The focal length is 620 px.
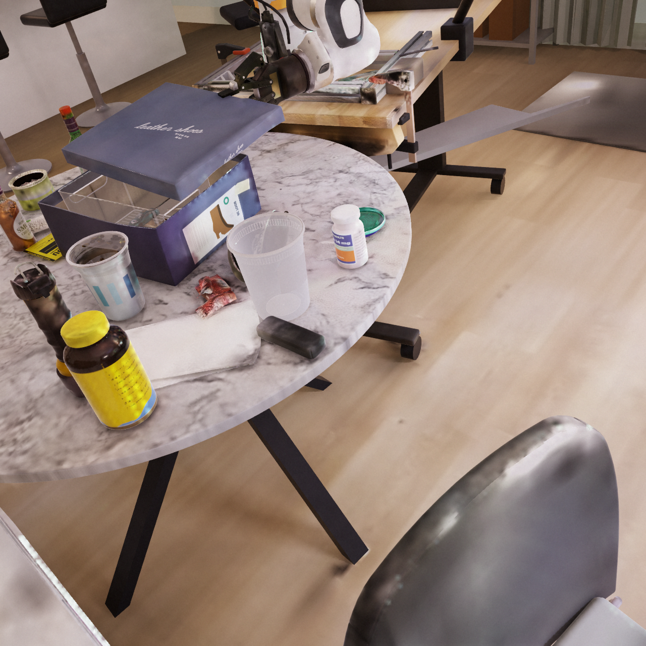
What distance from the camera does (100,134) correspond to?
1.15 meters

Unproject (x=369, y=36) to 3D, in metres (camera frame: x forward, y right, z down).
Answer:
(1.249, 0.094, -0.576)

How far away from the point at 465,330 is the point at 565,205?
0.83 m

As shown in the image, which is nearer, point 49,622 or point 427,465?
point 49,622

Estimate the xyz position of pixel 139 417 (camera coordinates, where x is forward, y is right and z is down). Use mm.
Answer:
(840, -248, 128)

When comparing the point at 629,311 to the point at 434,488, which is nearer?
the point at 434,488

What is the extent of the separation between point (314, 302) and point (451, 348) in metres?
1.03

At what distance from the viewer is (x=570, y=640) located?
78.5 cm

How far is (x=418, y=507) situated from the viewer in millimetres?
1528

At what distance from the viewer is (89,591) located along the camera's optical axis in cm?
150.0

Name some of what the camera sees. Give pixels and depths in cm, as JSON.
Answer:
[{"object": "yellow capped jar", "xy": [118, 377], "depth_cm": 79.1}, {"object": "tumbler", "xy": [116, 288], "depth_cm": 99.5}, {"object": "blue box cover", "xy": [202, 126], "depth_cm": 111.2}, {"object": "translucent plastic deli cup", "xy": [263, 240], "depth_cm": 97.7}]

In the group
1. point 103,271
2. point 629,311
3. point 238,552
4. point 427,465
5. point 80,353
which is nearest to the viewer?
point 80,353

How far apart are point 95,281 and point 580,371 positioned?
136.4 centimetres

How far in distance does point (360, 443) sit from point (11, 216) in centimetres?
101.6

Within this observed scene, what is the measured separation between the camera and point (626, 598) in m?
1.29

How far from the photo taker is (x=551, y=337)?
6.220ft

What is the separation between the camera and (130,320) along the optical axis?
3.408 ft

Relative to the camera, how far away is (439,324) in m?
2.02
